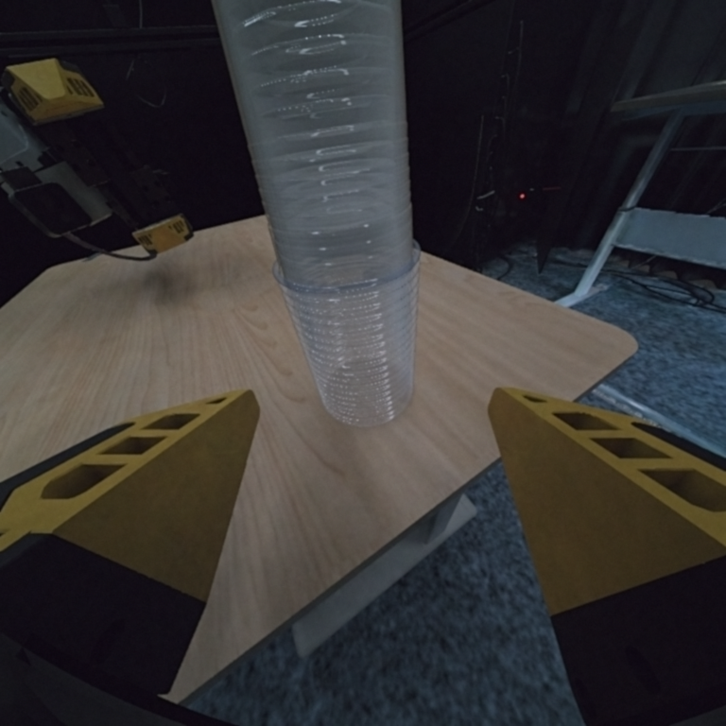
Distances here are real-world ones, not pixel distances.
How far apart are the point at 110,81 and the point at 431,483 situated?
1691 mm

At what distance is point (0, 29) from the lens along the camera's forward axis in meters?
0.774

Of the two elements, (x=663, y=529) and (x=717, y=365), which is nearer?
(x=663, y=529)

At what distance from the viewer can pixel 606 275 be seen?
1369mm

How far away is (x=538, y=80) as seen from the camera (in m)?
1.053

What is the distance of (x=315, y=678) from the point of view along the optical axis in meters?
0.465

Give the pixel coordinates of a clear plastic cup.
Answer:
[306, 160]

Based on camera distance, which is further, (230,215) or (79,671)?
(230,215)

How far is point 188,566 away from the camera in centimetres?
6.7

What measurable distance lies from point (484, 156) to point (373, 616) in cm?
171.2

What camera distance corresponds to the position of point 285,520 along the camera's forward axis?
12.6 centimetres

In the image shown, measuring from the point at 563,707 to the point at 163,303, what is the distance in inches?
35.81

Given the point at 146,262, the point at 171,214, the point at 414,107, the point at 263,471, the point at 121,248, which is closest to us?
the point at 263,471

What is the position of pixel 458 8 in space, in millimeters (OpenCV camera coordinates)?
(281, -1040, 713)

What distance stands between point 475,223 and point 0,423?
1.659 metres

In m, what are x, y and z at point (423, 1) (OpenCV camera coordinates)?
(0.267, -1.611, 1.084)

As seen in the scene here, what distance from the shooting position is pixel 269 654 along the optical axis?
49.3 cm

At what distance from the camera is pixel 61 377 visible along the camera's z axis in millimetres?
236
